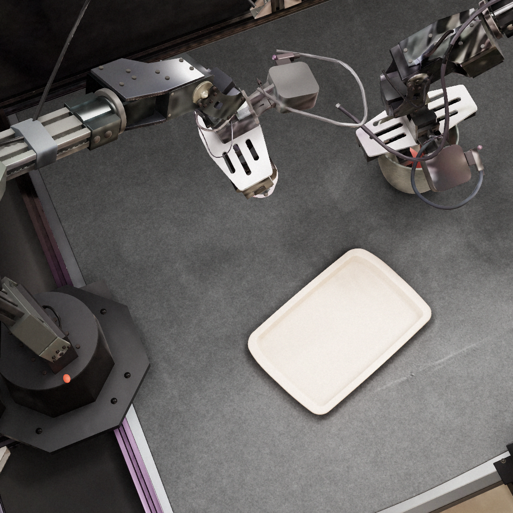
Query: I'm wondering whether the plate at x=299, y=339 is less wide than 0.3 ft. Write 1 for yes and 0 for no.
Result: 0
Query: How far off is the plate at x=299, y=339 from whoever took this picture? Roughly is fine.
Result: 4 ft
